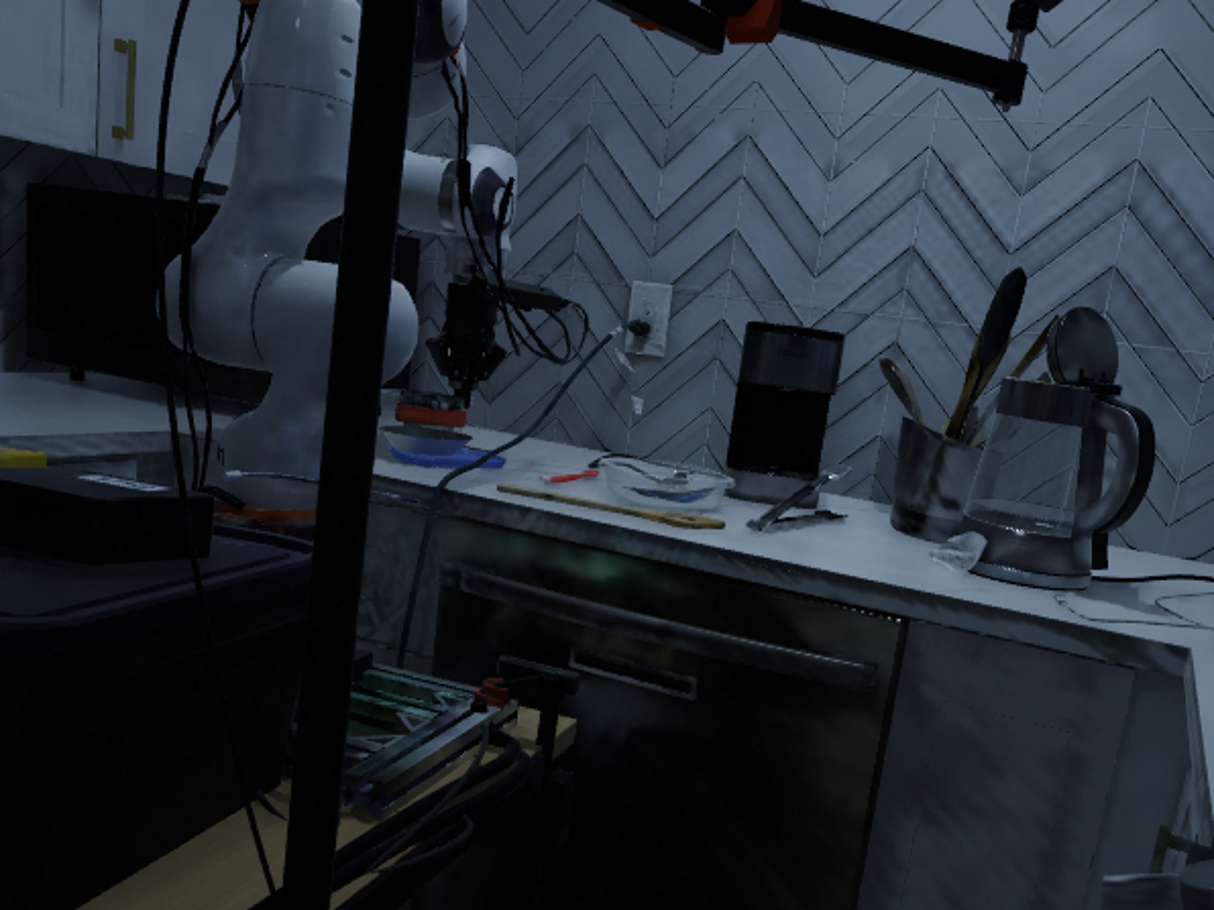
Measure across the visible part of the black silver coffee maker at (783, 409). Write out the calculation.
Real size ≈ 25.5 cm
Endpoints: (770, 504), (796, 326)
Apparent size = sqrt((796 - 770)^2 + (504 - 326)^2) = 180 px
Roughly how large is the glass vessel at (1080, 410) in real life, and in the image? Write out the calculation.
Real size ≈ 29.6 cm
Endpoints: (1035, 571), (1106, 322)
Apparent size = sqrt((1106 - 1035)^2 + (571 - 322)^2) = 259 px
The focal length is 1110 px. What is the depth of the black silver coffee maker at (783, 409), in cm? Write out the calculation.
Distance from the camera = focal length * real size / apparent size = 1110 * 25.5 / 180 = 157.2 cm
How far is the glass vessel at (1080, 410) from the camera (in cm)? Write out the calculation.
Distance from the camera = focal length * real size / apparent size = 1110 * 29.6 / 259 = 126.9 cm
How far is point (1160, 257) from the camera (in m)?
1.593
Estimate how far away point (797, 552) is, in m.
1.285
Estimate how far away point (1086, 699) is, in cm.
112.6
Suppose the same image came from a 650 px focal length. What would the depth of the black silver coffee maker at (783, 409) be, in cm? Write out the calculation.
Distance from the camera = focal length * real size / apparent size = 650 * 25.5 / 180 = 92.1 cm
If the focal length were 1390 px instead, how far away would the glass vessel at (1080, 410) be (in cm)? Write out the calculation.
Distance from the camera = focal length * real size / apparent size = 1390 * 29.6 / 259 = 158.9 cm
